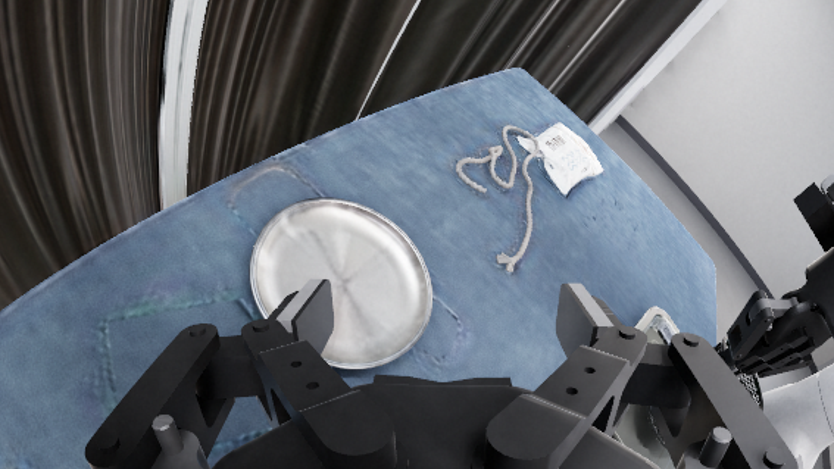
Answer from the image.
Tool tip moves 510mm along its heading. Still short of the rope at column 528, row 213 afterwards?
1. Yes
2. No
2. No
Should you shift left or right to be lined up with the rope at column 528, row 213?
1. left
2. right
2. right
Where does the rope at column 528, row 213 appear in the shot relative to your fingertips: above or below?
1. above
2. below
1. above
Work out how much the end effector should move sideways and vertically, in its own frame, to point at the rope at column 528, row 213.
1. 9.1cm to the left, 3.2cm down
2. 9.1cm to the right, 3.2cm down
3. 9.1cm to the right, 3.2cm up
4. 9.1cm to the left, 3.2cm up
2. 9.1cm to the right, 3.2cm down
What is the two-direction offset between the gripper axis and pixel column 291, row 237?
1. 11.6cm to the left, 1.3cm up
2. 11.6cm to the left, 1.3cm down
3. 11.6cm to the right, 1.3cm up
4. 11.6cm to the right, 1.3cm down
2. 11.6cm to the left, 1.3cm down
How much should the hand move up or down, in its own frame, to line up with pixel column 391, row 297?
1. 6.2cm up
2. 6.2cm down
2. 6.2cm down
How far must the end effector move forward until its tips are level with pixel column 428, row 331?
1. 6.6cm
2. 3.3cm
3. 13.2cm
3. 13.2cm
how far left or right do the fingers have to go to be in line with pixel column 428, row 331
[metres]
0.014m to the left
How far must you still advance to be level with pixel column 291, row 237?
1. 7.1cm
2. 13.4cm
2. 13.4cm
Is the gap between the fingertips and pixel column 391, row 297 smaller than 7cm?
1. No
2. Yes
1. No
